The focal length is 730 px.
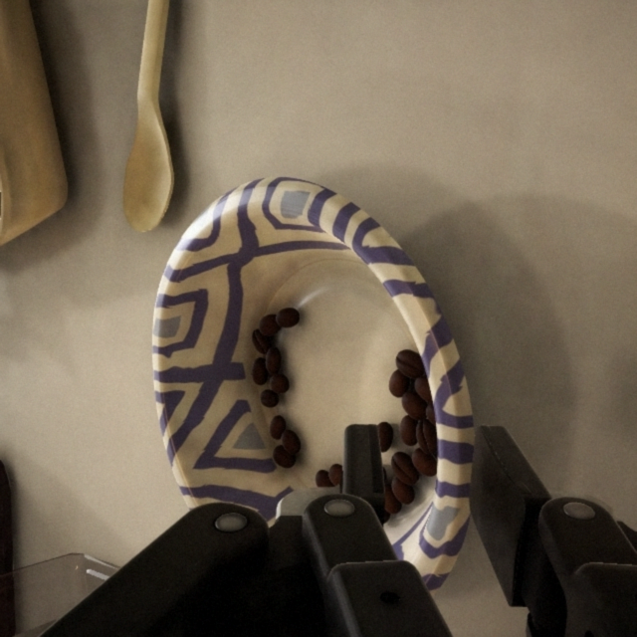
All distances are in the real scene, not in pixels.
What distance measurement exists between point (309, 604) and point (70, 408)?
35.2cm

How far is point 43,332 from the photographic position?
1.458 feet

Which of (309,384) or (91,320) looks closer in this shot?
(309,384)

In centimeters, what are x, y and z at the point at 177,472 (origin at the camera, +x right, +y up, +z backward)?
(-5.6, -6.1, -29.0)

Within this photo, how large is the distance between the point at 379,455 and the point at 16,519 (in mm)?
455

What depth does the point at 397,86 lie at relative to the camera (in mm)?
234

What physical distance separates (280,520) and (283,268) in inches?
6.19

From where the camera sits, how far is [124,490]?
1.316 feet

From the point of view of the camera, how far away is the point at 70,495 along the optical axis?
0.452 metres

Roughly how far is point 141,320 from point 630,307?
241 millimetres

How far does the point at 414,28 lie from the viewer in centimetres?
22.6

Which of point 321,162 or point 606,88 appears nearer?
point 606,88

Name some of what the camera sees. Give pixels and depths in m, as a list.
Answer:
- bean [406, 425]: 0.243 m
- spoon [145, 182]: 0.336 m

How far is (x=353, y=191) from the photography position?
0.253m

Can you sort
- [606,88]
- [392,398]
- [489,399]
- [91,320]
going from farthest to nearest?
[91,320]
[392,398]
[489,399]
[606,88]

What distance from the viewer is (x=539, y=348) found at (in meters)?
0.212

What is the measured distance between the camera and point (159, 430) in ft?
1.202

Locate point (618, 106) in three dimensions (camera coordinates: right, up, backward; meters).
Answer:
(0.076, 0.054, -0.186)
